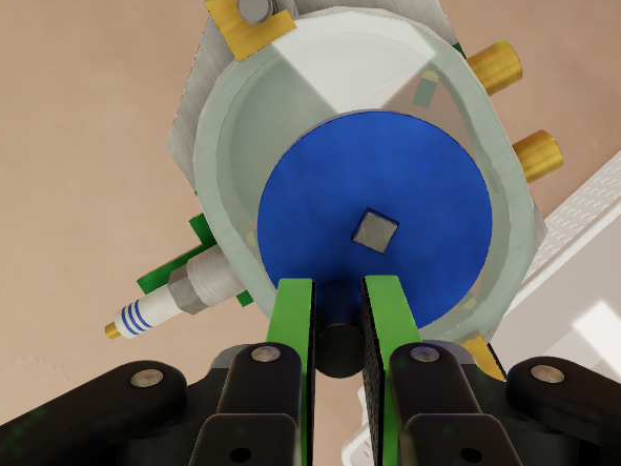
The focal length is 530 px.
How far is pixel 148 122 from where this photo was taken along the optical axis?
36.5cm

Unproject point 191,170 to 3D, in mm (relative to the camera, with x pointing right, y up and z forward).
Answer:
(-45, 23, 201)

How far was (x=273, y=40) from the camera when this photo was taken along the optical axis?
0.520ft

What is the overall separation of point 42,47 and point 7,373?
9.75 inches

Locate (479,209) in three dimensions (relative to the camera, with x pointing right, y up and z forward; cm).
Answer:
(4.6, 0.6, 14.1)

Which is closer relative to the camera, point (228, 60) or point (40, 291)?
point (228, 60)

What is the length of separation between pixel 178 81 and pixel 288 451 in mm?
333

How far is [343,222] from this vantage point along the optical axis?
0.469 feet

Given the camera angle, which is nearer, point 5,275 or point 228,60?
point 228,60

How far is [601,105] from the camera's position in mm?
353

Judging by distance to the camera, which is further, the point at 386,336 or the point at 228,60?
the point at 228,60

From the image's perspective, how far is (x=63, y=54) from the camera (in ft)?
1.163

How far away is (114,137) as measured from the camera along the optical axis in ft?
1.209

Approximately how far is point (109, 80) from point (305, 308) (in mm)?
302

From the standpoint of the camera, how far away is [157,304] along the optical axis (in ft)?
0.645

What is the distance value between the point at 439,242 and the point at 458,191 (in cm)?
1.5

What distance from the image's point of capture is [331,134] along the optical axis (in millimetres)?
136
